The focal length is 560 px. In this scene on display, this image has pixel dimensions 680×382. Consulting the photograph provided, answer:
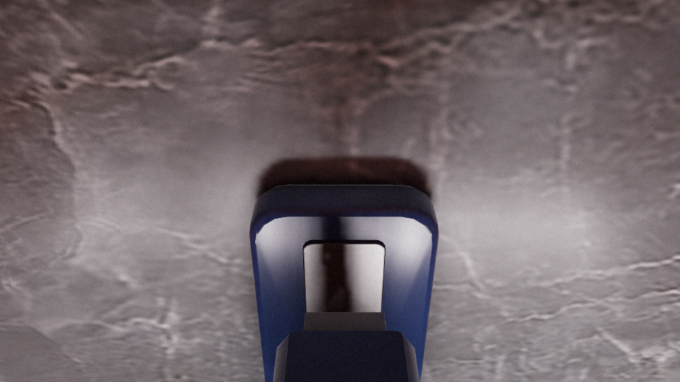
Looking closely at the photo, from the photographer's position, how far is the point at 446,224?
0.385 ft

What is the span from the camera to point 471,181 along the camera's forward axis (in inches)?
4.39

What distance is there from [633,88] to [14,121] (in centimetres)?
11.4

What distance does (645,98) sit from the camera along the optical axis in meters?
0.102

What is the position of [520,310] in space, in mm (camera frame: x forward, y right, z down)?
(131, 42, 28)

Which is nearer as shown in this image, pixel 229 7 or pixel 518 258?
pixel 229 7

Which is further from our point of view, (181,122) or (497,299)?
(497,299)

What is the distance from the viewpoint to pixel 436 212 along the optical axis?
0.116 meters

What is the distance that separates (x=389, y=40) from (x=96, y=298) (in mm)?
88

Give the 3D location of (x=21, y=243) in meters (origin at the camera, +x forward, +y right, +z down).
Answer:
(0.120, -0.068, 0.011)

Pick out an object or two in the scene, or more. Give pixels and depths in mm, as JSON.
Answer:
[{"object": "blue stapler", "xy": [321, 243], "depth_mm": 107}]

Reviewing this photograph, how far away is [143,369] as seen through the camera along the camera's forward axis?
14.2 cm

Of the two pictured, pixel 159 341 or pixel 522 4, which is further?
pixel 159 341

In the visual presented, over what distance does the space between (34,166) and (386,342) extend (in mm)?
77

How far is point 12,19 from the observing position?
94mm

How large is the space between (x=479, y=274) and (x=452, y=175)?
0.090 feet

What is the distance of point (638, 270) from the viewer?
4.91 inches

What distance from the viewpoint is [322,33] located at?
9.5 cm
